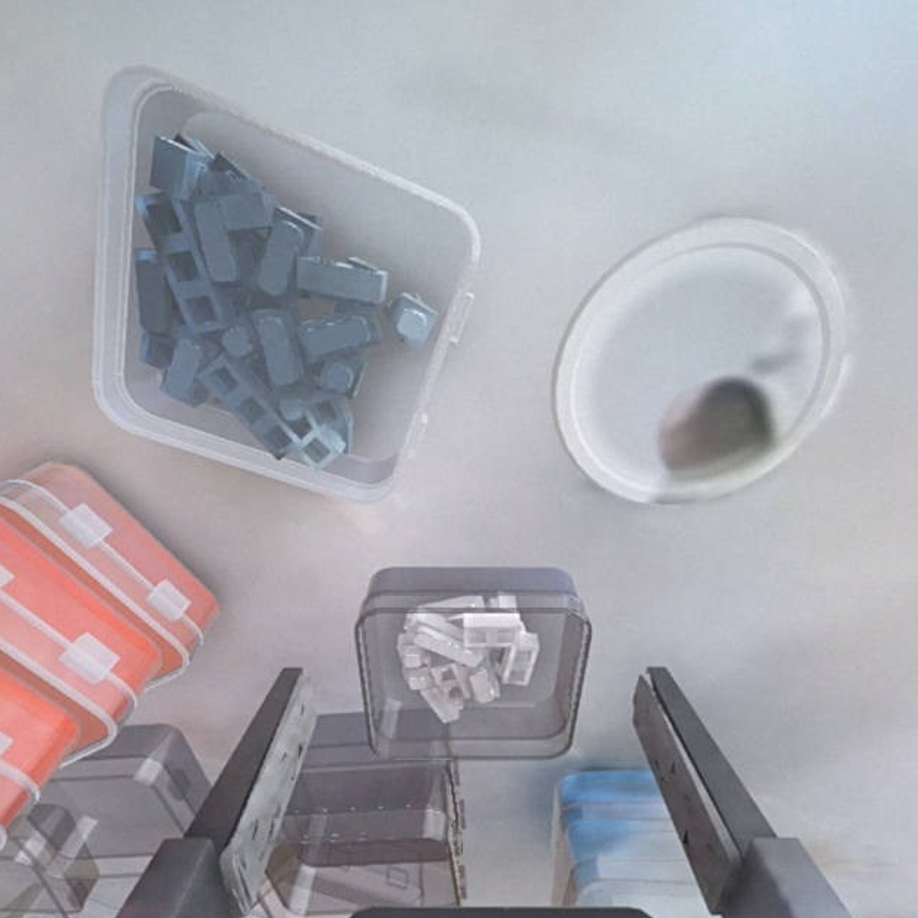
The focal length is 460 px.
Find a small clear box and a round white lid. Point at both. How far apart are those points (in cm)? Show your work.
Small clear box: at (480, 700), depth ≈ 11.7 cm
Round white lid: at (728, 314), depth ≈ 9.2 cm
Difference in the image plane ≈ 10.1 cm
Depth difference = 11.7 - 9.2 = 2.5 cm
Straight-line distance = √(difference in the image plane² + depth difference²) = √(10.1² + 2.5²) = 10.4 cm
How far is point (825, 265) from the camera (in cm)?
8.8
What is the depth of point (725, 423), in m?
0.10
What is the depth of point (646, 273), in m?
0.09
